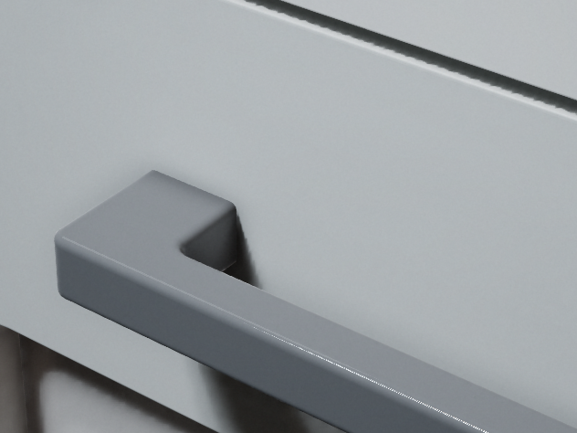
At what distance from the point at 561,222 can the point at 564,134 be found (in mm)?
15

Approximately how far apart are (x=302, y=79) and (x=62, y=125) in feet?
0.20

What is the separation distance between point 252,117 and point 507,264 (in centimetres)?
5.1

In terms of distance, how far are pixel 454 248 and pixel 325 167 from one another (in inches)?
1.01

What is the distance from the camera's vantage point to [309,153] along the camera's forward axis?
0.908ft

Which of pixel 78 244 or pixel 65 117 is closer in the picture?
pixel 78 244

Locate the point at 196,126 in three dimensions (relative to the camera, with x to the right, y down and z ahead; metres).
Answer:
(-0.016, -0.015, 0.290)

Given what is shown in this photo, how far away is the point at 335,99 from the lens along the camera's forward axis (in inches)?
10.55

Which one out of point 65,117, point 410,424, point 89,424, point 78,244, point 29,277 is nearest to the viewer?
point 410,424

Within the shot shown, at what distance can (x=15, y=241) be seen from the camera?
0.34m

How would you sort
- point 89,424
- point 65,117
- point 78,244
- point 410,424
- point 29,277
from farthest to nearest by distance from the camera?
point 89,424
point 29,277
point 65,117
point 78,244
point 410,424

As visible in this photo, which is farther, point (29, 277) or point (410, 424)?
point (29, 277)

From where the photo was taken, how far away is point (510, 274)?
26.2 cm

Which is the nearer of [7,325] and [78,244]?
[78,244]

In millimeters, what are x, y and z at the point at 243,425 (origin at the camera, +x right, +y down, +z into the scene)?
(-9, 39, 319)

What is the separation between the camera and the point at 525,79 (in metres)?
0.24

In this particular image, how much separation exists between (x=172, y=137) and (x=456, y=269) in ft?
0.19

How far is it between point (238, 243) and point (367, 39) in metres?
0.05

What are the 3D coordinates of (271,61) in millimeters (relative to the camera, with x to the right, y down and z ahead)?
(-3, -25, 273)

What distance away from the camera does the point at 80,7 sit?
29.5 cm

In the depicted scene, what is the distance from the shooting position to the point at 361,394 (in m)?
0.25

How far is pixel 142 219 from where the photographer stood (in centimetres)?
28.8

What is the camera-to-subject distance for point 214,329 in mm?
269
